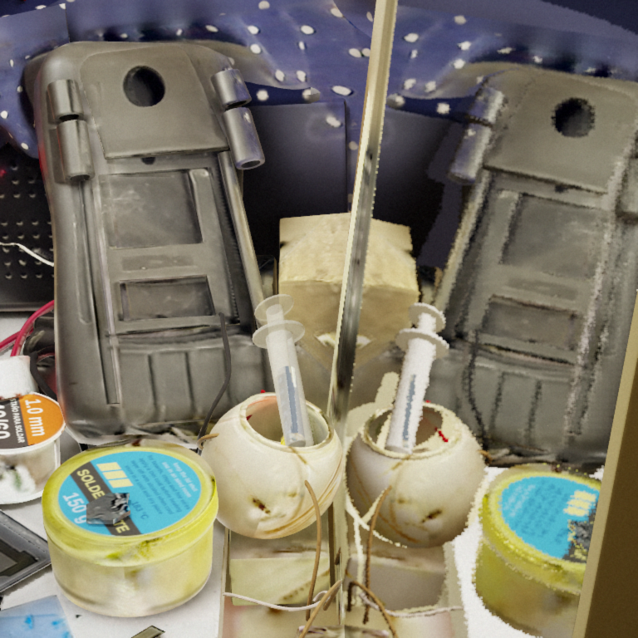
### What is the depth separation between the spot at <557, 38> and the spot at <270, 97>, the farther of the two?
60.4cm

### What is the depth separation between the spot at <557, 195> and the curved wire at pixel <320, 527>, the farther of the two?
50.5cm

### What is the depth separation between the spot at <550, 633> and the spot at <49, 451>, the farther of the two?
57.9cm

### Tell me the distance from the viewpoint to the syringe at pixel <296, 426>.
111.9cm

### Could you estimate how much farther the spot at <189, 341> is from the camera than the spot at <490, 93>?
43.2cm

### In the actual world, the syringe at pixel <296, 426> is how far from the curved wire at pixel <320, 527>?
4.6cm

